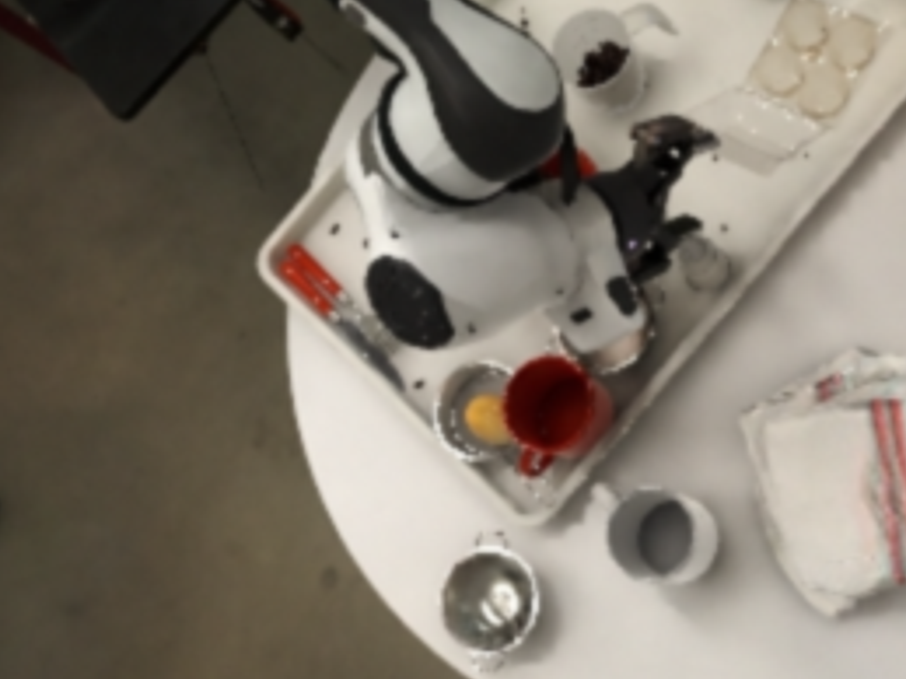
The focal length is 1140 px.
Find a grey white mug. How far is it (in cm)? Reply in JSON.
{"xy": [669, 551], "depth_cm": 107.0}
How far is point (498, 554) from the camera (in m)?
1.094
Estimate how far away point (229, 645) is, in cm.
203.2
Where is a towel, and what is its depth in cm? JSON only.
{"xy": [879, 505], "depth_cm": 94.6}
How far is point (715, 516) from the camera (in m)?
1.069
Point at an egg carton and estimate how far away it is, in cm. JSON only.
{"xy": [760, 117], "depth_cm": 107.0}
